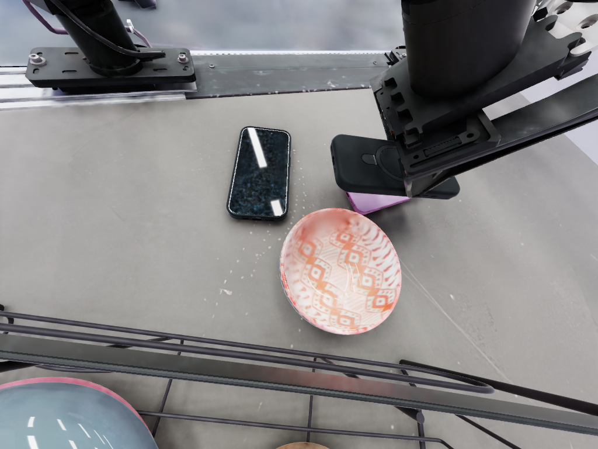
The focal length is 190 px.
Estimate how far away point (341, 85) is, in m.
0.377
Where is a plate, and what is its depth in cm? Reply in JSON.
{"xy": [50, 379], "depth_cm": 13.2}
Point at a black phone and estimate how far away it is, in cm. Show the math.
Position in the image: (263, 192)
Endpoints: (235, 170), (287, 173)
Size in pixels = √((287 - 235)² + (173 - 170)²) = 52 px
Actual size ≈ 7.0 cm
Distance from the camera = focal length · actual size / size in pixels = 190 · 7.0 / 52 = 25.6 cm
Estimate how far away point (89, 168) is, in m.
0.234
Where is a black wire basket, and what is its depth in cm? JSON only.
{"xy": [80, 361], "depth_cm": 4.8}
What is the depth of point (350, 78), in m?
0.391
